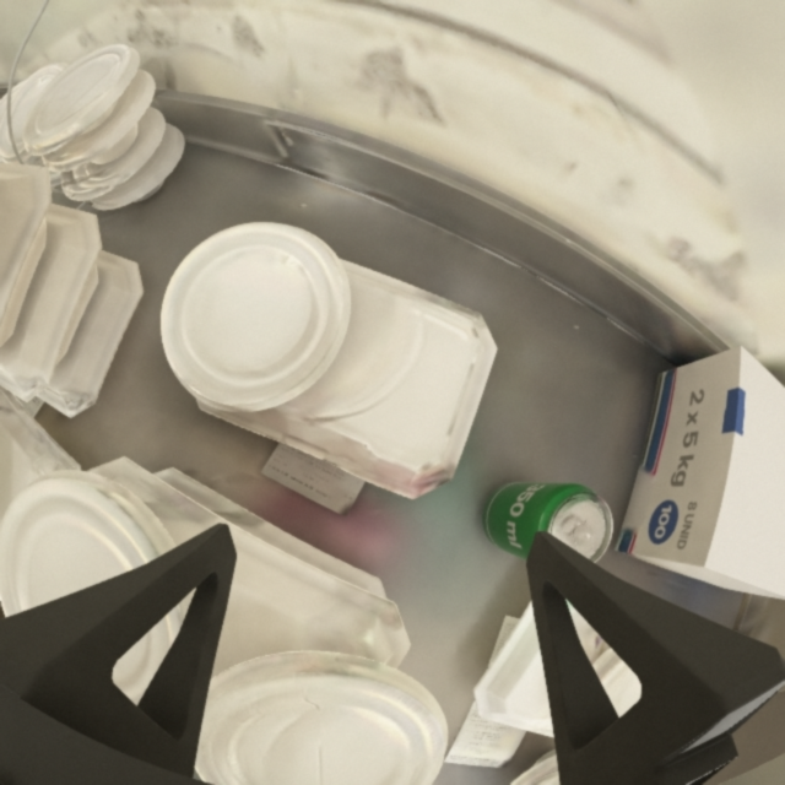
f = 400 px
**How much should the hand move in the plane perpendicular to the gripper's axis to point right at pixel column 313, row 172? Report lengths in mm. Spell it out.**
Eighty-eight millimetres to the left; one hundred fifty-nine millimetres up

**how far should the hand go to the side and up or down to be in front of the white bowl at pixel column 109, row 77
Report lengths in mm. Spell it out.**
Two hundred forty-four millimetres to the left; two hundred fifty-six millimetres up

**Along the hand's own axes, what displacement gets it to pixel column 129, row 269? Report lengths in mm. Spell it out.**
Two hundred forty-seven millimetres to the left; seventy-one millimetres up; two hundred forty-six millimetres forward

**how far is pixel column 613, row 682 off the gripper line vertically in the hand cam
Report lengths in mm. Spell it out.**
Two hundred five millimetres down

**What depth would a depth sensor at the camera report for the white bowl at pixel column 109, row 77? Report lengths in mm. Spell it out.**
Two hundred three millimetres

**How much more must the gripper move forward for its fingers to be level with pixel column 313, row 172? Report lengths in mm. Spell it out.**
Three hundred eighty-four millimetres

**You're trying to reach pixel column 613, row 682. Move left or right?**
Right

